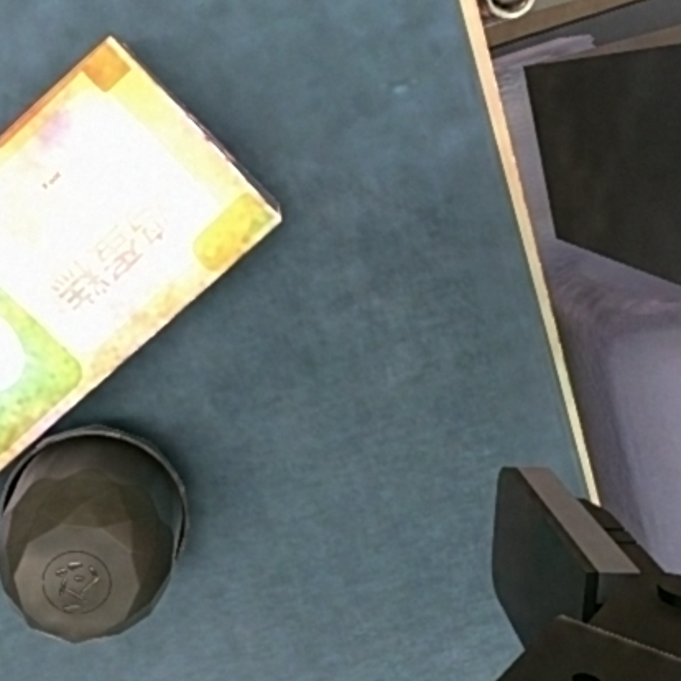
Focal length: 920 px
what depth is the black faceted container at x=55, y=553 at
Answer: roughly 34cm
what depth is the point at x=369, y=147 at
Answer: roughly 39cm
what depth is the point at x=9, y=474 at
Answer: roughly 41cm
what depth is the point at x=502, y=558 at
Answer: roughly 15cm
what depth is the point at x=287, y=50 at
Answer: roughly 38cm
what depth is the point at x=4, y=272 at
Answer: roughly 34cm
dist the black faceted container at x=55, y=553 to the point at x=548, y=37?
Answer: roughly 78cm
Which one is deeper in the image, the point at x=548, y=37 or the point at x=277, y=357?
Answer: the point at x=548, y=37
